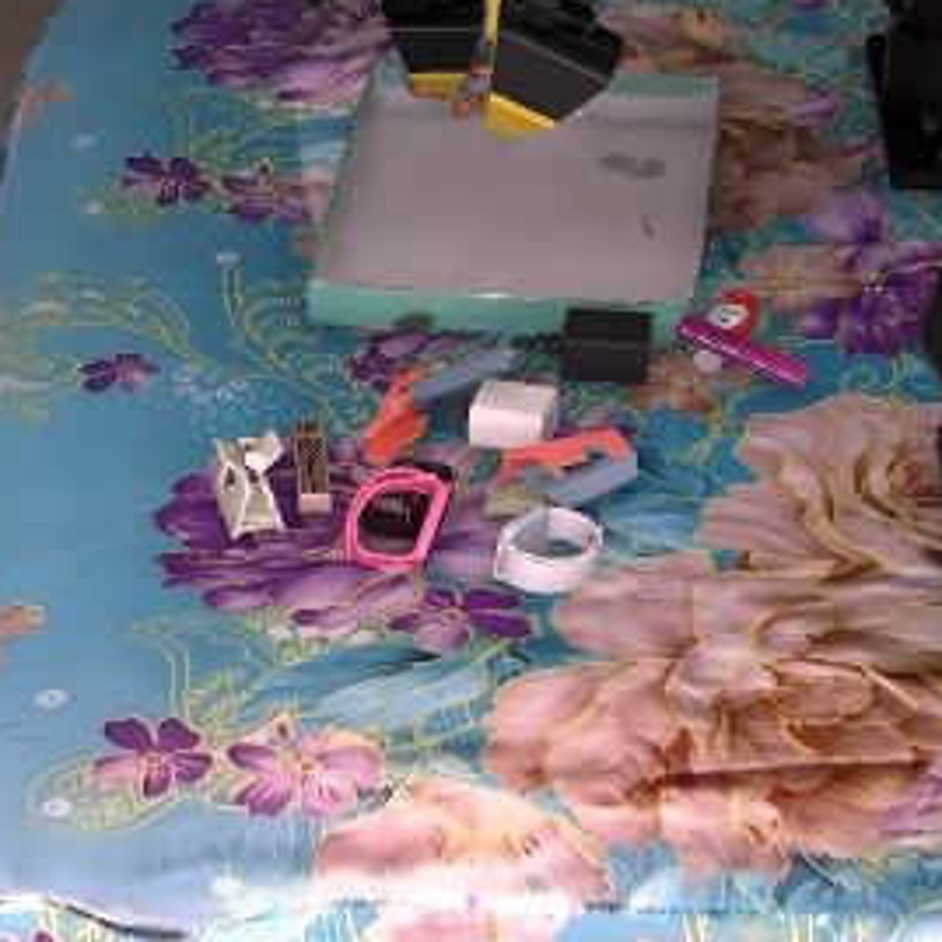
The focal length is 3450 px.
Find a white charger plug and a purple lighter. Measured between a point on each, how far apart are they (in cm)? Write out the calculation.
White charger plug: pixel (520, 404), depth ≈ 197.9 cm
Purple lighter: pixel (716, 334), depth ≈ 203.1 cm
Offset in the image plane ≈ 12.9 cm
Depth offset = 203.1 − 197.9 = 5.2 cm
Distance = √(offset in the image plane² + depth offset²) = √(12.9² + 5.2²) = 13.9 cm
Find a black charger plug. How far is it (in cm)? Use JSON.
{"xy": [614, 355], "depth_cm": 203.2}
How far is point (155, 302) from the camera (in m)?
2.15
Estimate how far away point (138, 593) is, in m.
1.88
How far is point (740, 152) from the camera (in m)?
2.28
